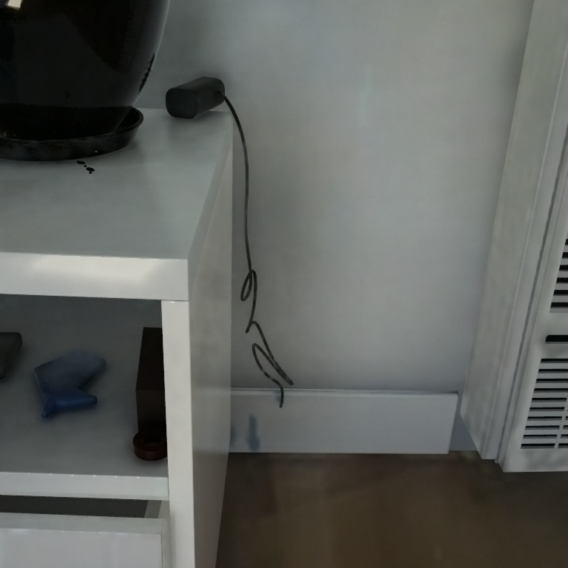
> How far away does the plant saucer at <8, 152> sit from the point where this was shot? Answer in centimetres. Leave out the unit.
67.3
> From the camera's point of view, which is nearer: pixel <443, 226> or the black charger at <198, 95>?
black charger at <198, 95>
> From where this photo was taken, how far away is pixel <458, 61>? Answer in centimetres. Leave out the unit.
94.5
> what depth is pixel <485, 426> at
Answer in centimetres. Leave out the unit.
107.8
> I'd like to know the distance between the black charger at <198, 95> and pixel <473, 449>. Answer in centimetres. Leave out the unit.
77.5
> Quick one: depth of pixel <473, 449>? Answer in centimetres. Leave out the unit.
123.7
> How far is pixel <430, 125> from me, looking through this camera? Answer in centimetres. Leave out the unit.
98.2
